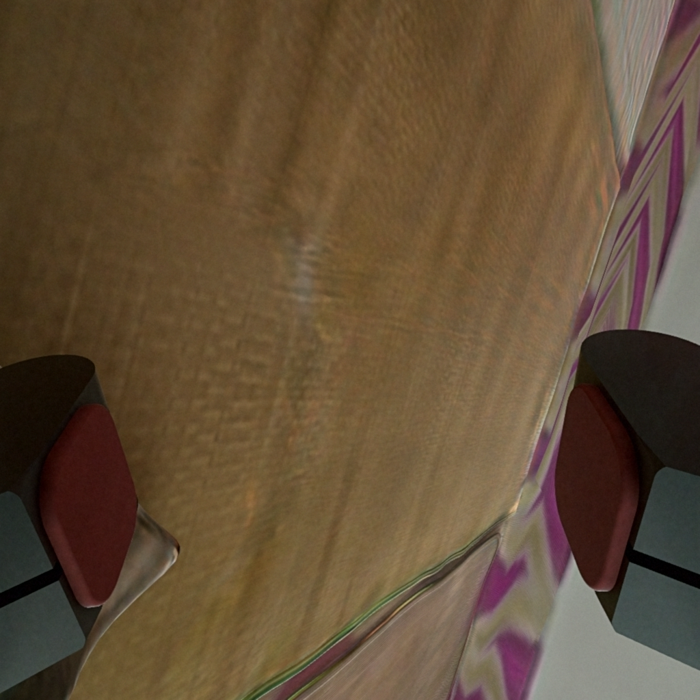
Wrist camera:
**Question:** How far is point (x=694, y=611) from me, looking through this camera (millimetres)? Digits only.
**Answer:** 80

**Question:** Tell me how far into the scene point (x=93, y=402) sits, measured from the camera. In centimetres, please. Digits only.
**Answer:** 10.4

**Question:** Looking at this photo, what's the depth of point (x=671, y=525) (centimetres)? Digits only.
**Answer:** 7.6

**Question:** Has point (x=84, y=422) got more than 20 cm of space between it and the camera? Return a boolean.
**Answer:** false

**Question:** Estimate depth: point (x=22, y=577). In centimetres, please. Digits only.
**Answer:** 8.1

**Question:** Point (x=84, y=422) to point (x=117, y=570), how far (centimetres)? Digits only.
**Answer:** 3.2

